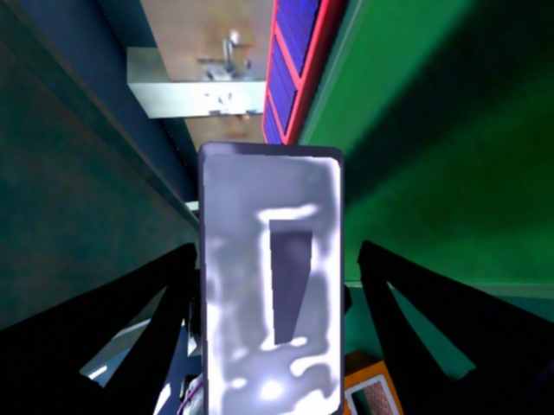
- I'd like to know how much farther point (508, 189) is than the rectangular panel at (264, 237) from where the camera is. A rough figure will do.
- 2 in.
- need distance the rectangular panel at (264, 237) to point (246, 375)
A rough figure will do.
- 3 in.
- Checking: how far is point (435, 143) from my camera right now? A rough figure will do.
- 8 in.
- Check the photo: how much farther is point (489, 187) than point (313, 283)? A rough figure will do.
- 2 in.
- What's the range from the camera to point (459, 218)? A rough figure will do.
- 8 in.
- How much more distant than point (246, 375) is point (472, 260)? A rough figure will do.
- 3 in.
